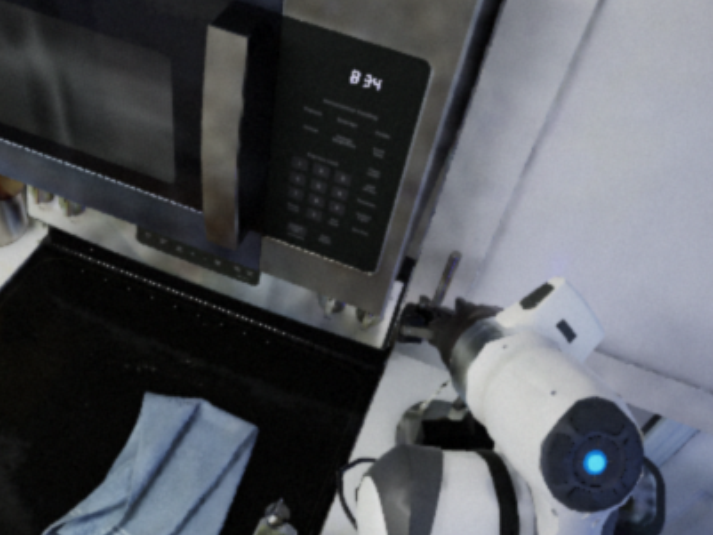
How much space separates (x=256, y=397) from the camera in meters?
1.333

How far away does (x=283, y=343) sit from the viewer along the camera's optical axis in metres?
1.419

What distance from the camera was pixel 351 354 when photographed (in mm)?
1404

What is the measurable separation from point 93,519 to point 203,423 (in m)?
0.240

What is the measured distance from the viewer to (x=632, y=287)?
0.755m

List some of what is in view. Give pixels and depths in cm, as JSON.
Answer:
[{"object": "blue towel", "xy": [180, 512], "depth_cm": 115.4}]

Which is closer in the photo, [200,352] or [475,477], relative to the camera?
[475,477]

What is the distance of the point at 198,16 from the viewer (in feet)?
1.978

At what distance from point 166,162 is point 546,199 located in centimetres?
38.5

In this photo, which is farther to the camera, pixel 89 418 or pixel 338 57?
pixel 89 418

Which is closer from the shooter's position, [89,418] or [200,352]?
[89,418]

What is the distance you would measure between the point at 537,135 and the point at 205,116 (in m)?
0.297

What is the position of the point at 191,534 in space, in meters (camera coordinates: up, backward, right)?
(-0.428, -1.146, -0.265)

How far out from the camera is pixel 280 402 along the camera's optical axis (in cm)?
133.3

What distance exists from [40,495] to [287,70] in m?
0.890

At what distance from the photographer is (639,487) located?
1.125 metres

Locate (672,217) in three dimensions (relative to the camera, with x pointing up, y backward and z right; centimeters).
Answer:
(4.6, -68.2, 29.2)

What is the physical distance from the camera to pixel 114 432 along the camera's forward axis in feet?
4.078
